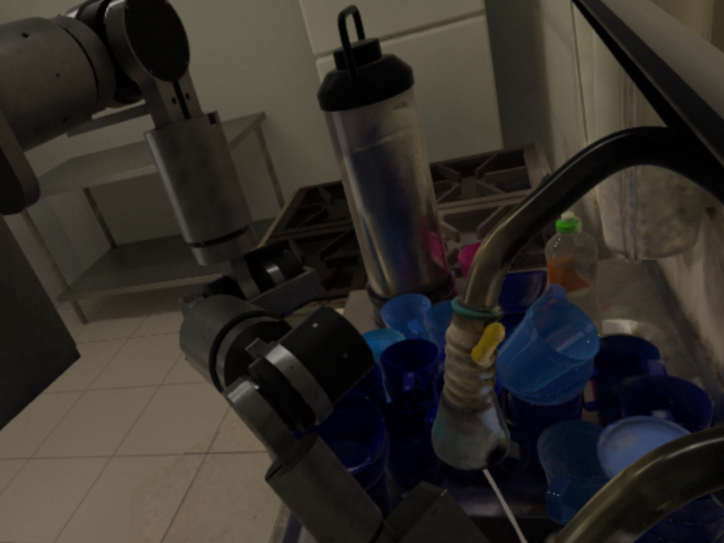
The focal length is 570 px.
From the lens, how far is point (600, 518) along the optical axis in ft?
0.592

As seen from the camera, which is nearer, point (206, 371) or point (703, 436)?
point (703, 436)

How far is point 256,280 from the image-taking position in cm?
65.5

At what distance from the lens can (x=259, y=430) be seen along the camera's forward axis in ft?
1.299

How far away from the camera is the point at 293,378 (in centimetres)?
40.6

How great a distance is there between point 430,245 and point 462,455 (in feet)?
2.101

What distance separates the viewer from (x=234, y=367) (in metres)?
0.470

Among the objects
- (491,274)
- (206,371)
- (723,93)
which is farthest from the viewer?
(206,371)

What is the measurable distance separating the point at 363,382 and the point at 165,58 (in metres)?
0.492

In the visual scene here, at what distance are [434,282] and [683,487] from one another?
0.828 metres

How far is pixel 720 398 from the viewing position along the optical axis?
710mm

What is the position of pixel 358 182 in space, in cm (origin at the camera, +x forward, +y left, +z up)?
(90.8, 0.7, 13.9)

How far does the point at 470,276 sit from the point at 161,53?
41.9cm

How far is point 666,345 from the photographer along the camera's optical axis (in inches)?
33.32

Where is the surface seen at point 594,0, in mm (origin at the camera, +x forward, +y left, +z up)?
(206, -79, 93)

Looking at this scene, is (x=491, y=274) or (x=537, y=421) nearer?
(x=491, y=274)

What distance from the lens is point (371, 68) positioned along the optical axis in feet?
2.734
